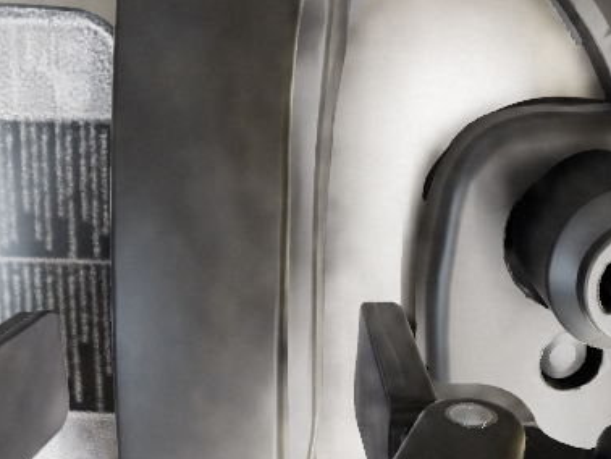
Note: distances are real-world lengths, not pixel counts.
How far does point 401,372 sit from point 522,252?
0.055 metres

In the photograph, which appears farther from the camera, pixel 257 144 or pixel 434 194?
pixel 434 194

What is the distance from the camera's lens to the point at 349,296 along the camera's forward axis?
158mm

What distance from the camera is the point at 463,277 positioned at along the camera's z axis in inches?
5.79

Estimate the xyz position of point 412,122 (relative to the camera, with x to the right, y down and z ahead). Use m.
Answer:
(0.022, -0.022, 0.151)

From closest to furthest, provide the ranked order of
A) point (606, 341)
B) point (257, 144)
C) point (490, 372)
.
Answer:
point (257, 144), point (606, 341), point (490, 372)

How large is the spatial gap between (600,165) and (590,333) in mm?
31

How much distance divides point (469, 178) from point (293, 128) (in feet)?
0.117

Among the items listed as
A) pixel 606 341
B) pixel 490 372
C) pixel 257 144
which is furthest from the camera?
pixel 490 372

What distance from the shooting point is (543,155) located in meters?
0.142

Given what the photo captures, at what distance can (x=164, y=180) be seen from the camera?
0.105m

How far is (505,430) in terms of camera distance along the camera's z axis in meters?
0.079

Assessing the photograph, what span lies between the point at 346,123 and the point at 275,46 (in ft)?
0.149

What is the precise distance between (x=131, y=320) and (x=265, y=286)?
0.066 ft

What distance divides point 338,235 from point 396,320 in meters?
0.041

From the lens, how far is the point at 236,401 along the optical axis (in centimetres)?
10.9

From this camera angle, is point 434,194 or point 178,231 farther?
point 434,194

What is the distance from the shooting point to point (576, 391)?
0.155 m

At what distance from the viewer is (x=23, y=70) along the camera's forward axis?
0.149 m

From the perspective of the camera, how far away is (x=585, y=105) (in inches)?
5.96

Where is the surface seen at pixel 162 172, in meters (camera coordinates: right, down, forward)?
(-0.020, -0.008, 0.105)

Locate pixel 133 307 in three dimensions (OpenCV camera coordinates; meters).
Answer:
(-0.025, 0.011, 0.107)
